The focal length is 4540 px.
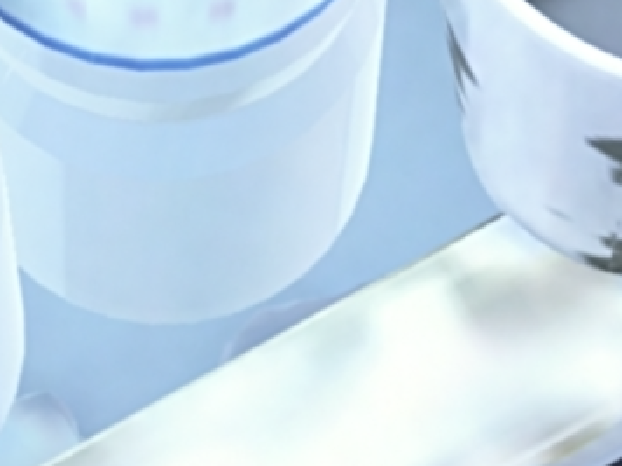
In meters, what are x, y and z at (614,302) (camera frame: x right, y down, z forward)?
(0.041, 0.009, 0.618)

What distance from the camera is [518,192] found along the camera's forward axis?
60.4 cm

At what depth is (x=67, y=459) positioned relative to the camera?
611mm

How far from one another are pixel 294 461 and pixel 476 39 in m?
0.083

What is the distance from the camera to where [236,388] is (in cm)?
61.3

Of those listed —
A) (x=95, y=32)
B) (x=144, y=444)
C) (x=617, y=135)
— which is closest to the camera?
(x=95, y=32)

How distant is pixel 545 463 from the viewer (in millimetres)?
615

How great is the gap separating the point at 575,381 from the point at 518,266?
0.018 meters

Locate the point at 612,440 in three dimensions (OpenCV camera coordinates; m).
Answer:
(0.041, 0.029, 0.624)

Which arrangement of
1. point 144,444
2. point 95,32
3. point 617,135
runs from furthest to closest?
1. point 144,444
2. point 617,135
3. point 95,32

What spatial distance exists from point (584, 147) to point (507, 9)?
39 millimetres

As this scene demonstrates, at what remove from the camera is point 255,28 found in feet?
1.692

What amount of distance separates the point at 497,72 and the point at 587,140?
0.014 metres

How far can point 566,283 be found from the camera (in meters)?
0.619

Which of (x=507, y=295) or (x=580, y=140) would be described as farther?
(x=507, y=295)

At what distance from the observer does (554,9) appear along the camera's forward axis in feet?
2.082

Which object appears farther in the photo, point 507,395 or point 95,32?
point 507,395

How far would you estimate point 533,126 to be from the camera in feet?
1.849

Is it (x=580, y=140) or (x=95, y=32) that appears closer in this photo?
(x=95, y=32)

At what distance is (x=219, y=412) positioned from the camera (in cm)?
61.2

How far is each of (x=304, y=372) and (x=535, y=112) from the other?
72 millimetres

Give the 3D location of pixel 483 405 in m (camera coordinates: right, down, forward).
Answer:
(0.023, 0.023, 0.613)

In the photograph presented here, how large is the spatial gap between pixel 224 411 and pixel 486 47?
3.33 inches
